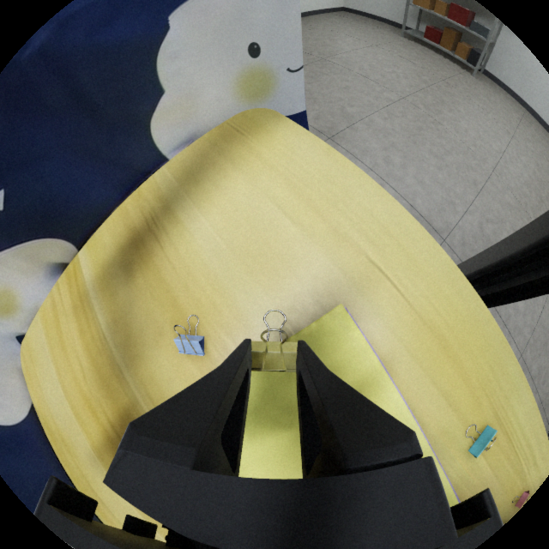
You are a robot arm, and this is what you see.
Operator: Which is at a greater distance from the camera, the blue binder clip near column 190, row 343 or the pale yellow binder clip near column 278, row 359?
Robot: blue binder clip
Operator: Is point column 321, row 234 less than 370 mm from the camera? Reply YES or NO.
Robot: YES
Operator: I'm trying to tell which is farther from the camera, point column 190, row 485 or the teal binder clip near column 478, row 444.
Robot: teal binder clip near column 478, row 444
